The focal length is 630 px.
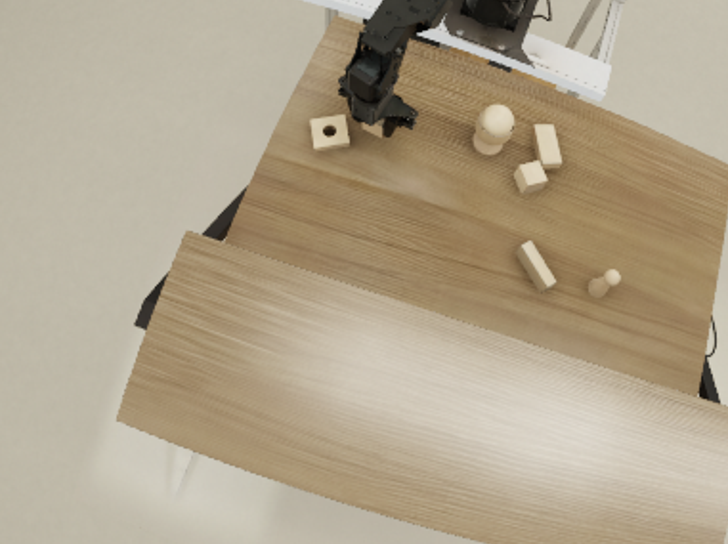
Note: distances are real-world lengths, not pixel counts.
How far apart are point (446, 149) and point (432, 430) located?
0.387 m

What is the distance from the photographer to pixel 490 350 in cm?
59.6

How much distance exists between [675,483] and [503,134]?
0.455m

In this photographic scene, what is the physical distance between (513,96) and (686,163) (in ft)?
0.890

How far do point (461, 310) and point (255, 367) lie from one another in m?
0.273

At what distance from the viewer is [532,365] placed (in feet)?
1.942

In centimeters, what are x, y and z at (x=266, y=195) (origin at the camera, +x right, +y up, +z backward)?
(-12.3, 9.5, -78.2)

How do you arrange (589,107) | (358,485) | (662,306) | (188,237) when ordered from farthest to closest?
(589,107) → (662,306) → (188,237) → (358,485)

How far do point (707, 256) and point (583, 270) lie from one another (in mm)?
193

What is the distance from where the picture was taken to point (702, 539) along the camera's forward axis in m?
0.539

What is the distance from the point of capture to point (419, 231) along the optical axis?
77.1 cm

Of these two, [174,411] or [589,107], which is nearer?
[174,411]

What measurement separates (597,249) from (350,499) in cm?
45.0

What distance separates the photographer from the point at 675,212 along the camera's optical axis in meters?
0.788

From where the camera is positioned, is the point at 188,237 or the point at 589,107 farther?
the point at 589,107

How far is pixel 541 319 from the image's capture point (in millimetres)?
742

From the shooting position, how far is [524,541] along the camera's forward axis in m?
0.543

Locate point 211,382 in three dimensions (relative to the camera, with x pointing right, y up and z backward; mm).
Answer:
(-148, -102, -584)

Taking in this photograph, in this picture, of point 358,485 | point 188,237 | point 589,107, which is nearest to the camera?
point 358,485

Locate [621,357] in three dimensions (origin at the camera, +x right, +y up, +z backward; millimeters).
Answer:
(319, -106, -729)

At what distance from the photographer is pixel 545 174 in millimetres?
798

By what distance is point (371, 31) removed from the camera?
0.592 metres

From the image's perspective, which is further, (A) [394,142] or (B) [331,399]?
(A) [394,142]
